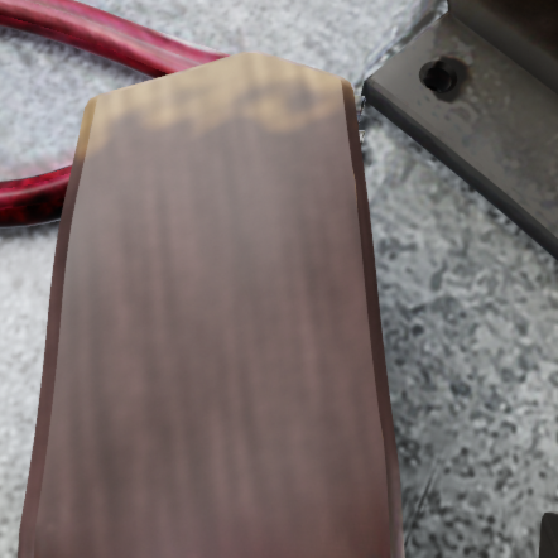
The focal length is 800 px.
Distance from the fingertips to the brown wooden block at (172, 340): 4.7cm.
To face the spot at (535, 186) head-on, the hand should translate 8.9cm right and 4.2cm up.
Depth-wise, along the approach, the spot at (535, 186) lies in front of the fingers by 13.2cm.
